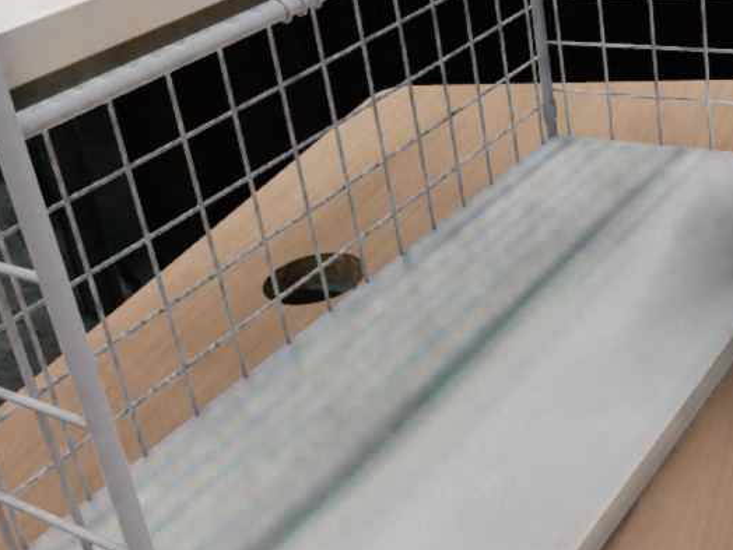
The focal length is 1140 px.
What distance is the wire rack at (x=300, y=504) from the camera at?
Options: 52.6 cm | 35.9 cm | 112.9 cm | 77.1 cm
Answer: 35.9 cm
Which of point (x=365, y=414) or point (x=709, y=116) is the shorter distance from the camera?
Options: point (x=709, y=116) | point (x=365, y=414)
Answer: point (x=365, y=414)
Tell me the distance from the viewpoint to point (x=77, y=326).
Options: 32.8 cm | 63.2 cm | 121.6 cm | 17.0 cm
Answer: 17.0 cm
